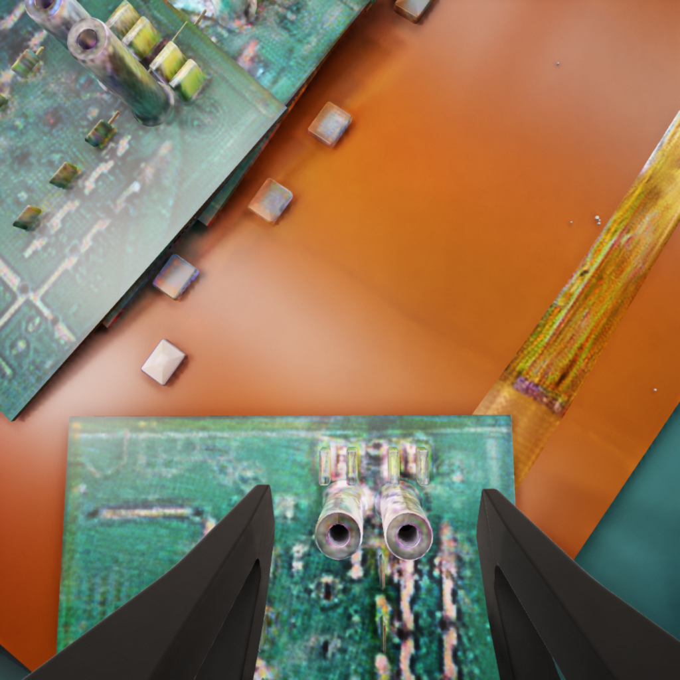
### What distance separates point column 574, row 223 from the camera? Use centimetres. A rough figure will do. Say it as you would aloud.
fifteen centimetres

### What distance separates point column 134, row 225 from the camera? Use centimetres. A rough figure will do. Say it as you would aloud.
fourteen centimetres

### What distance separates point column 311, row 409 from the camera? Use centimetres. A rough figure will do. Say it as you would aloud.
fourteen centimetres

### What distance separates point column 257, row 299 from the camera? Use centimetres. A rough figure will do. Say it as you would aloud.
fifteen centimetres

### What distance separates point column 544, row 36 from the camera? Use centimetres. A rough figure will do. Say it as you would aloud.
fifteen centimetres

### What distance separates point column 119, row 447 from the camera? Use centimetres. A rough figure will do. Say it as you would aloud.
fourteen centimetres

